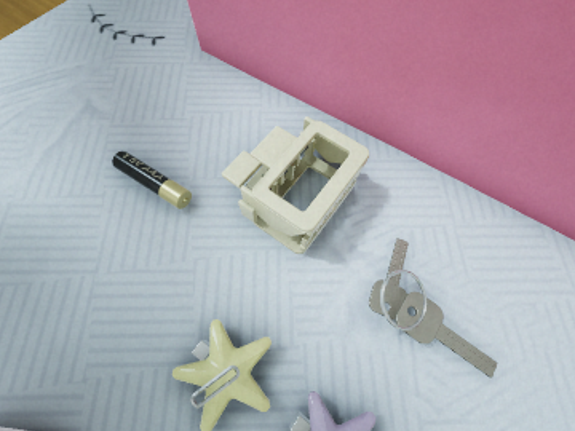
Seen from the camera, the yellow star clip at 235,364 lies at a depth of 10.8 centimetres.
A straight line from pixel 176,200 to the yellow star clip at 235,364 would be 7.8 centimetres long.
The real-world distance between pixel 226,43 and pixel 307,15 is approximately 6.4 centimetres.
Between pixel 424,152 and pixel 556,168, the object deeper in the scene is pixel 424,152.
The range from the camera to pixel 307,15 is 13.4 centimetres.
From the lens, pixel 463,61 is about 11.3 centimetres away.
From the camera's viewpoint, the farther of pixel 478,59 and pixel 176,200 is pixel 176,200.
